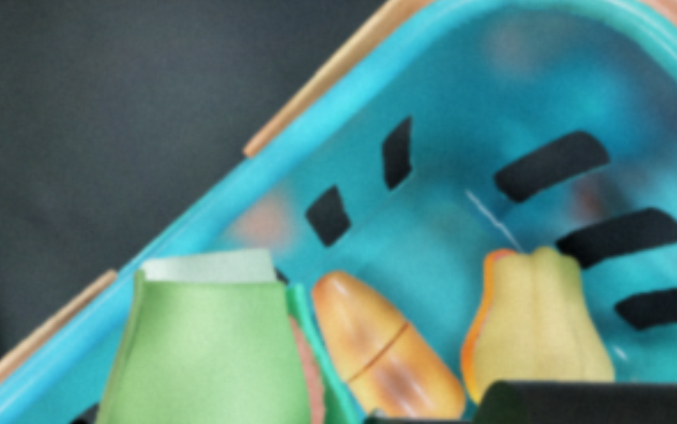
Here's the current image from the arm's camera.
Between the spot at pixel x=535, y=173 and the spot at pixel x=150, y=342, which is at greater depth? the spot at pixel x=535, y=173
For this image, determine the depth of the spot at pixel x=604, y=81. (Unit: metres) 0.222 m
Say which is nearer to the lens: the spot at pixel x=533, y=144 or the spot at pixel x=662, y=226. the spot at pixel x=533, y=144
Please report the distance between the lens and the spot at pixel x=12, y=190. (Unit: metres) 0.318 m
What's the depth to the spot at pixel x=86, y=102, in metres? 0.321 m
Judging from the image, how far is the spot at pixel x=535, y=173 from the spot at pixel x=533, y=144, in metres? 0.052 m
